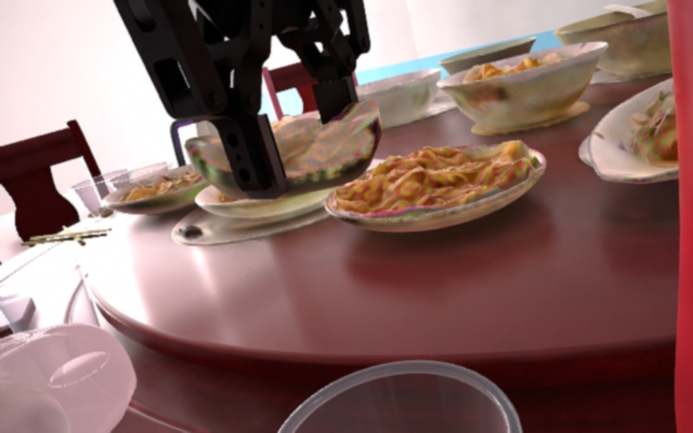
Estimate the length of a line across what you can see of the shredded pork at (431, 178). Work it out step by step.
Actual size: about 17.0 cm
Edges: (333, 198), (536, 158)
Size in the image = sqrt((536 - 333)^2 + (198 - 158)^2) = 207 px
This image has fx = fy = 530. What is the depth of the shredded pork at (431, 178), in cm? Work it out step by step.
Depth = focal length * actual size / size in the image = 530 * 17.0 / 207 = 43.5 cm
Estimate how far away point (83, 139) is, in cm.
168.9
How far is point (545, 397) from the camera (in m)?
0.258
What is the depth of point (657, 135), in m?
0.378
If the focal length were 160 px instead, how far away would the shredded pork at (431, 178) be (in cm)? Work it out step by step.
Depth = focal length * actual size / size in the image = 160 * 17.0 / 207 = 13.1 cm
